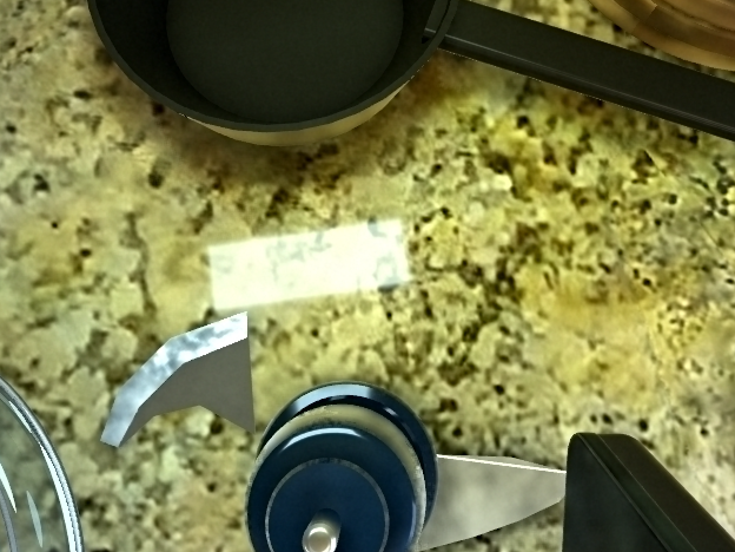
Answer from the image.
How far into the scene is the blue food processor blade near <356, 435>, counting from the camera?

From the viewpoint of this photo, the blue food processor blade near <356, 435> is 5.0 inches away.

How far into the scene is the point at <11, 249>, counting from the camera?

From the viewpoint of this photo, the point at <11, 249> is 10.4 inches away.

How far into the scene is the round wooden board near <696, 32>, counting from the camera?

From the viewpoint of this photo, the round wooden board near <696, 32> is 10.4 inches away.

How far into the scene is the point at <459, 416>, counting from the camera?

From the viewpoint of this photo, the point at <459, 416> is 9.9 inches away.

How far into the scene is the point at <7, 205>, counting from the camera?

From the viewpoint of this photo, the point at <7, 205> is 10.6 inches away.

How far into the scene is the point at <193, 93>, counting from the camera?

From the viewpoint of this photo, the point at <193, 93> is 10.6 inches away.

